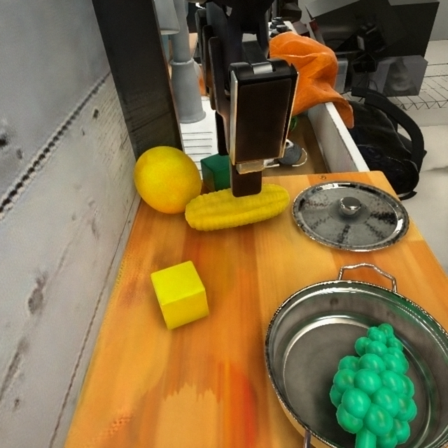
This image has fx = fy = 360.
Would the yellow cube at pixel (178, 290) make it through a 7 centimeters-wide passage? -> Yes
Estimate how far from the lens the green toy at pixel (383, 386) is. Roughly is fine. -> Roughly 17 centimeters.
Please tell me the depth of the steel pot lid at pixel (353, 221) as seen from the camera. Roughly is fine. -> About 30 centimeters from the camera.
